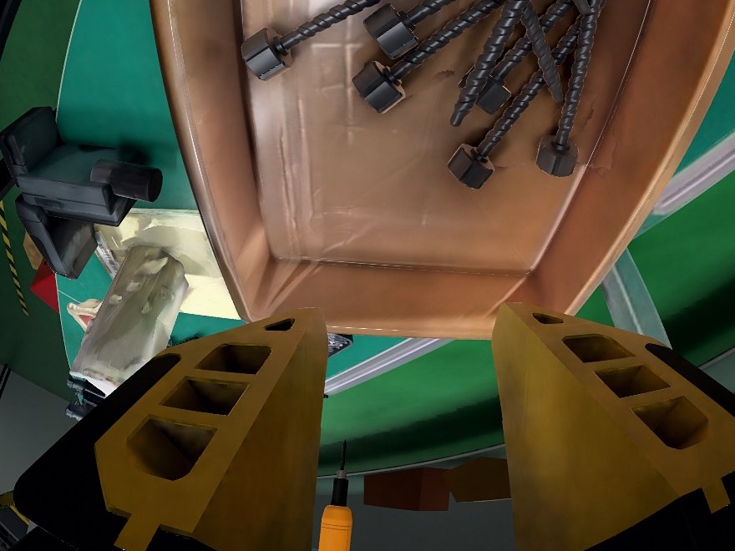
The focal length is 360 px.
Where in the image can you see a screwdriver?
(338, 516)

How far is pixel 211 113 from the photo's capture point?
0.514 ft

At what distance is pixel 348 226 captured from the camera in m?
0.27

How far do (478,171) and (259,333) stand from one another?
16.8 centimetres

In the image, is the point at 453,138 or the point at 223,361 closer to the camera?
the point at 223,361

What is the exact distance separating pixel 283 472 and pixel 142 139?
0.831 ft

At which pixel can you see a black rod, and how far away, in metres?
[271, 48], 0.145 metres

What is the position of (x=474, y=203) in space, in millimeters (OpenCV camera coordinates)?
(75, -51, 245)

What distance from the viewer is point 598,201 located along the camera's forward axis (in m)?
0.20

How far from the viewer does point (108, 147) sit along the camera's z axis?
0.21 m

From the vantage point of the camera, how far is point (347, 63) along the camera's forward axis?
0.569 feet

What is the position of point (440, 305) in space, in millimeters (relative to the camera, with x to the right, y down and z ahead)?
(57, 24, 280)

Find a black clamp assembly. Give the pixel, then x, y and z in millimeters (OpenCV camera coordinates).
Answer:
(57, 194), at (-218, -53, 186)

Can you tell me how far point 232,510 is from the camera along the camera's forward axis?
3.3 cm

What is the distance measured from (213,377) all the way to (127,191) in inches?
8.05

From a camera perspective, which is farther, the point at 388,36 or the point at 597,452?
the point at 388,36

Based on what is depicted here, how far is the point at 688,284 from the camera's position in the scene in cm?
31.6

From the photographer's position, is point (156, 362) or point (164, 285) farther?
point (164, 285)

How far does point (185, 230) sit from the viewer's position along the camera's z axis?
0.901 ft

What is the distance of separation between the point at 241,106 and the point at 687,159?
1.052 feet
